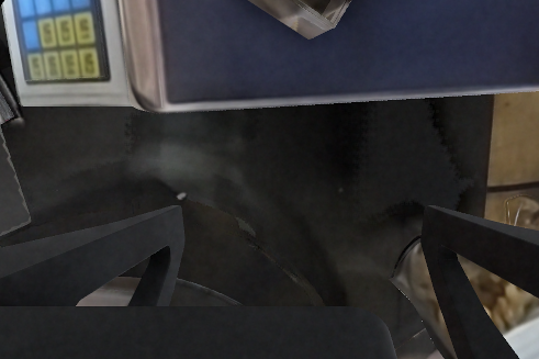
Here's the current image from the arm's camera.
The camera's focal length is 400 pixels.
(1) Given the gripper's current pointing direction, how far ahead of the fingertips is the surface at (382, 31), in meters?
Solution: 0.092 meters
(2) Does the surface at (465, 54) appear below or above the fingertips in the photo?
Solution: above
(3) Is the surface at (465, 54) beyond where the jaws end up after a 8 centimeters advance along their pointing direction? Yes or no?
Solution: yes
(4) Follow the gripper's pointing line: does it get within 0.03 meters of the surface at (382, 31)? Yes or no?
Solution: no
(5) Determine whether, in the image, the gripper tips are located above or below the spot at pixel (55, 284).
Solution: above
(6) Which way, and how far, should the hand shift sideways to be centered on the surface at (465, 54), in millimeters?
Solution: right by 88 millimeters
